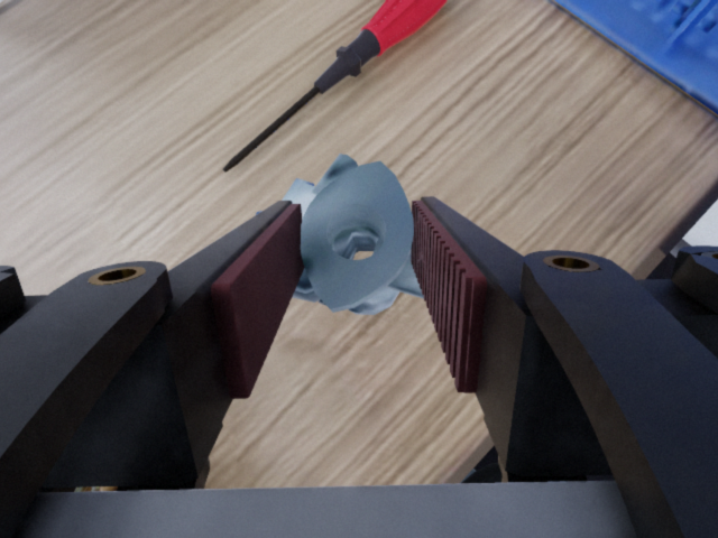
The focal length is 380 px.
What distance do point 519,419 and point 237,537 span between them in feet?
0.126

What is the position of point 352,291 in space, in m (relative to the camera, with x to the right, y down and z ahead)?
(-0.002, 0.007, 0.114)

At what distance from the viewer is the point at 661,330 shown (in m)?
0.030

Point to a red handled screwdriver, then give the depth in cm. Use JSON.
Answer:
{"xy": [357, 53], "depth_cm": 23.2}

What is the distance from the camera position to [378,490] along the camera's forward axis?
0.074ft

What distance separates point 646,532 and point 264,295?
6.7cm

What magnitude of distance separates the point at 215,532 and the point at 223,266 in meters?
0.048

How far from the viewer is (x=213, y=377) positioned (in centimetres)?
5.7

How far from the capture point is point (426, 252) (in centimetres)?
9.4

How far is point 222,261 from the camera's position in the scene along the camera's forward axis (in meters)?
0.065

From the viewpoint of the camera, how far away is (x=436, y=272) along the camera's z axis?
0.265 feet

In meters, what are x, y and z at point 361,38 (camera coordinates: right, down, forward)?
(0.002, -0.143, 0.233)

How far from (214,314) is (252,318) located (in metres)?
0.010

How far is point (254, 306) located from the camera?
6.9 cm

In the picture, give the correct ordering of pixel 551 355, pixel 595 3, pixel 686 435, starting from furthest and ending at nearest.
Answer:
pixel 595 3
pixel 551 355
pixel 686 435

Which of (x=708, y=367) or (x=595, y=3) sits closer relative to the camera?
(x=708, y=367)

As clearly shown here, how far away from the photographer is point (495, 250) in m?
0.066

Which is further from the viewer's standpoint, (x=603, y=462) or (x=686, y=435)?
(x=603, y=462)
